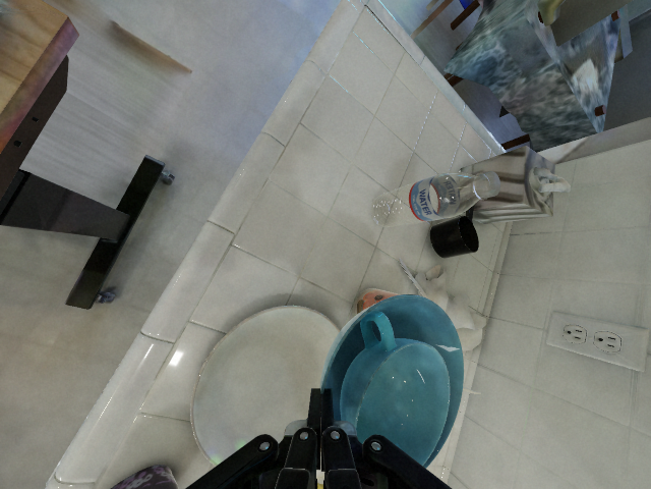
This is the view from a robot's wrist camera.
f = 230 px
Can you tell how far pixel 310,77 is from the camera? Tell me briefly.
That's 381 millimetres.
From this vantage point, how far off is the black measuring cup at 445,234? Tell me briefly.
I'd say 442 millimetres.
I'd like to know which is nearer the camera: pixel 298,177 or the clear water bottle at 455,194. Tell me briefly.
The clear water bottle at 455,194, I think.
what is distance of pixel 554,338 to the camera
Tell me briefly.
Somewhere near 437 millimetres.
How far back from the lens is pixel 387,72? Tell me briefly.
Depth: 456 millimetres.
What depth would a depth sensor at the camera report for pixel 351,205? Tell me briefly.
Its depth is about 409 millimetres.
